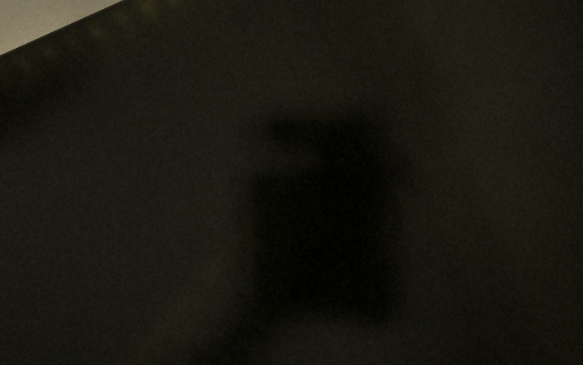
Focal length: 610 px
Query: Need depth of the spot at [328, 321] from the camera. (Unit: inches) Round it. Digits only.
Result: 9
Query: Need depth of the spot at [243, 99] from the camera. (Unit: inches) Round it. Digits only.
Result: 9
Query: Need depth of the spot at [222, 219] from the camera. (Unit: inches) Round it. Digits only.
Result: 9
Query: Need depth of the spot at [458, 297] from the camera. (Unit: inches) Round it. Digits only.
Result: 9
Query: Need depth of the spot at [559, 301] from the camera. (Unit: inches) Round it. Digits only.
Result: 9
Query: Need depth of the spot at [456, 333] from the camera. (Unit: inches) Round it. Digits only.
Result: 9
